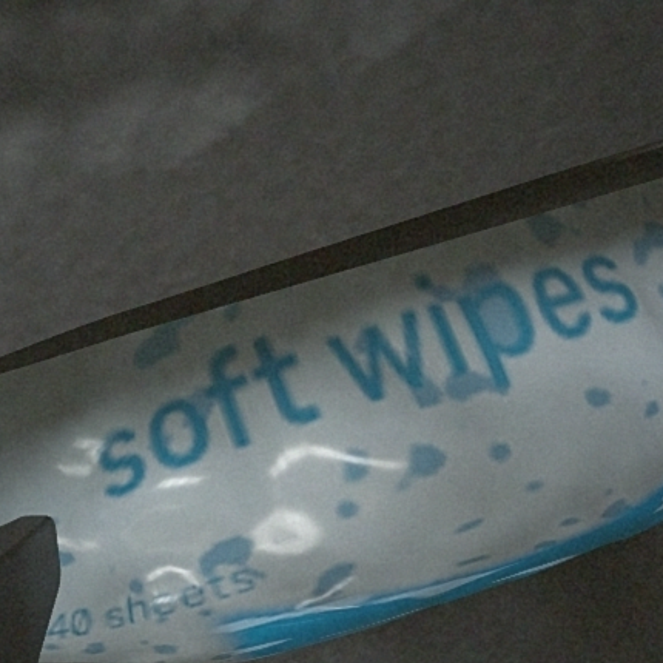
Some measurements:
> Give the sideways, vertical and forward/back distances from the fingertips to the point at (591, 122). Answer in cm. Leave out the unit. Count right and down and forward as positive.
[3.0, -5.6, 1.7]
